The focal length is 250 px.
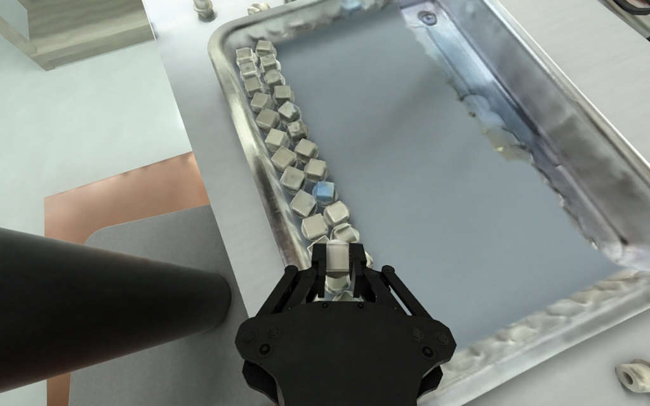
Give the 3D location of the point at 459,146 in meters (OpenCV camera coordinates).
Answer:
(0.156, -0.066, 0.294)

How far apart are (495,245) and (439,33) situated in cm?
29.2

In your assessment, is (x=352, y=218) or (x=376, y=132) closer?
(x=352, y=218)

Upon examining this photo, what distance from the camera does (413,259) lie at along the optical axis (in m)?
0.255

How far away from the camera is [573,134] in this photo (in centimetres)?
26.7

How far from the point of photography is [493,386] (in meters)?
0.183

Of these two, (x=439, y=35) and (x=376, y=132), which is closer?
(x=376, y=132)

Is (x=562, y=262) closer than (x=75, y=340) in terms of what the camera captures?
No

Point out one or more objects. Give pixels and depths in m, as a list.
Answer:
- plug (341, 210): 0.243 m

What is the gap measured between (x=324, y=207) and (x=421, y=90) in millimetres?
197

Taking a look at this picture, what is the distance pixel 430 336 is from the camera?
106 millimetres

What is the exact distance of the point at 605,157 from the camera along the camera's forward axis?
250mm

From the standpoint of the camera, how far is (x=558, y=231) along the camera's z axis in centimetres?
26.1

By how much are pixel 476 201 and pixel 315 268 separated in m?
0.213

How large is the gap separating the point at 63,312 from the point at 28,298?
0.031 m

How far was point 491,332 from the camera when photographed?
22.3 cm

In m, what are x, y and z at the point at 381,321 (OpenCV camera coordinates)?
(0.025, 0.052, 0.111)

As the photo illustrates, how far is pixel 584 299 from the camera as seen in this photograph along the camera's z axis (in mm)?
216
